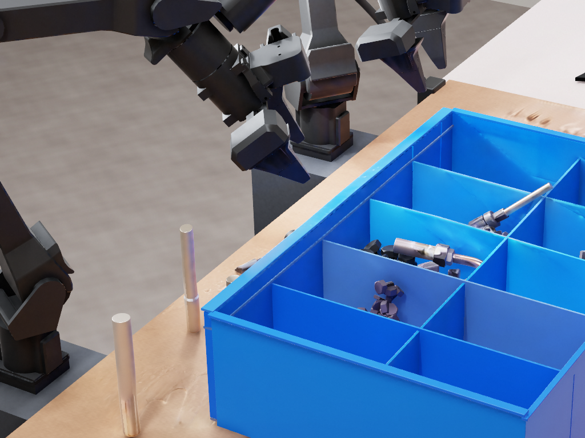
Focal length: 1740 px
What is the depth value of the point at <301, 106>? 2.30m.
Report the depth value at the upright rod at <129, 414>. 1.78m.
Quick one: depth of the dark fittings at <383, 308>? 1.86m.
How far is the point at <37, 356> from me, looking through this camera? 1.87m.
